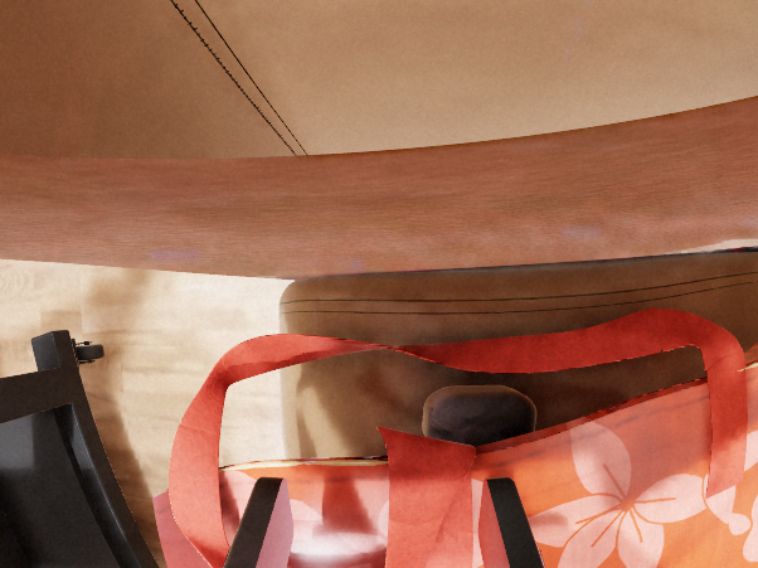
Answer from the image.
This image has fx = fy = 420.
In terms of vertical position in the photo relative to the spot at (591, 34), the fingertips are further down.
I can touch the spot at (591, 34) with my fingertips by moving 98 mm to the right, 143 mm up and 115 mm forward.
